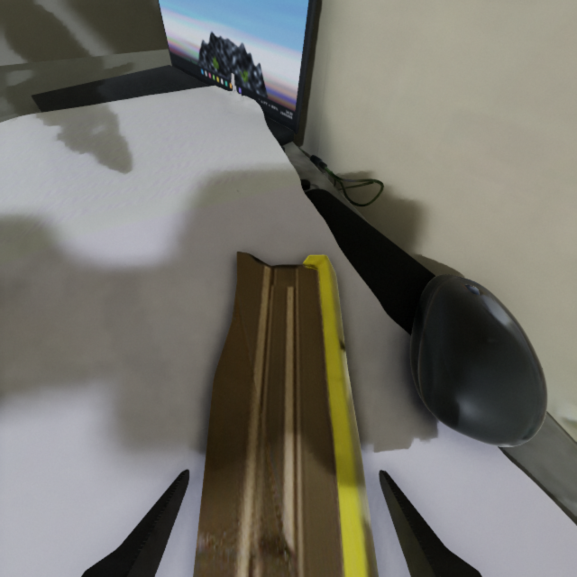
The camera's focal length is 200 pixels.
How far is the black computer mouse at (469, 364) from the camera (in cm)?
10.4
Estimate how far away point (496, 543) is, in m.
0.088
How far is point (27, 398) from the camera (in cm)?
11.6
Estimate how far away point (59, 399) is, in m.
0.116
